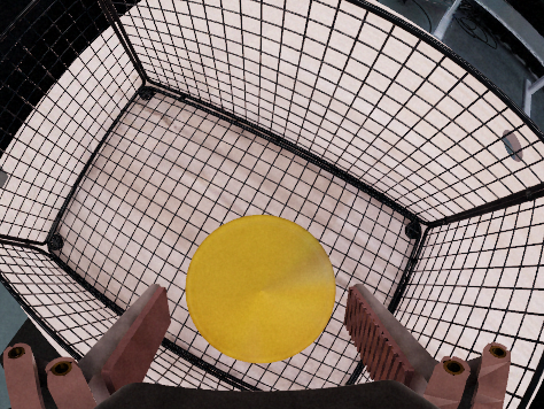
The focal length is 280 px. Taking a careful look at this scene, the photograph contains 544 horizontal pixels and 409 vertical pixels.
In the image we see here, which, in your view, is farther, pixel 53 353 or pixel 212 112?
pixel 53 353

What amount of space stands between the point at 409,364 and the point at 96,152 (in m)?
0.285

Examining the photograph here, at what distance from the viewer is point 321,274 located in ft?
0.342

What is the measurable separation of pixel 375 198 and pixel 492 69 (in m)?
1.811

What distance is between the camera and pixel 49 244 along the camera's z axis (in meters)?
0.207

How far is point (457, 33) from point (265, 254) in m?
1.959

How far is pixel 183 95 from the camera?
24.6cm

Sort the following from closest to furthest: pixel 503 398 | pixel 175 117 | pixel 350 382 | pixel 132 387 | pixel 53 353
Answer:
pixel 132 387, pixel 503 398, pixel 350 382, pixel 175 117, pixel 53 353

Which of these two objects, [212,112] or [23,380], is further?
[212,112]

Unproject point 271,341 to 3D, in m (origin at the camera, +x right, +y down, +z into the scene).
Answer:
(0.000, 0.053, 0.097)

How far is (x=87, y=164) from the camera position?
22.5 centimetres

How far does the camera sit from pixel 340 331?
0.671 feet

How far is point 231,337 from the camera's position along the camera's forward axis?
0.318 ft

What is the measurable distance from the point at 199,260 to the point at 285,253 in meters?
0.033

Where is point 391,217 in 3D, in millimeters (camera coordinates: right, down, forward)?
(107, 11, 230)

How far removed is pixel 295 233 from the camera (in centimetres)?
10.7

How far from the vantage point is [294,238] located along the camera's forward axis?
0.107m

